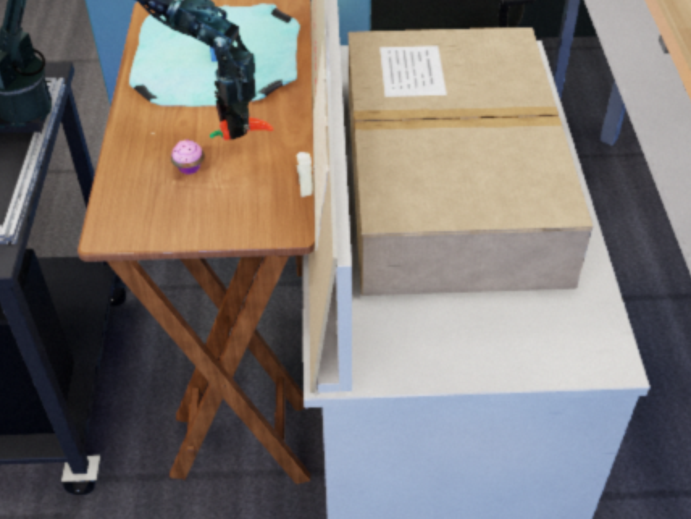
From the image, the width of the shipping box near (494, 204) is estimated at 33cm.
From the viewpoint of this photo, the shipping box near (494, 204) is 135cm away.
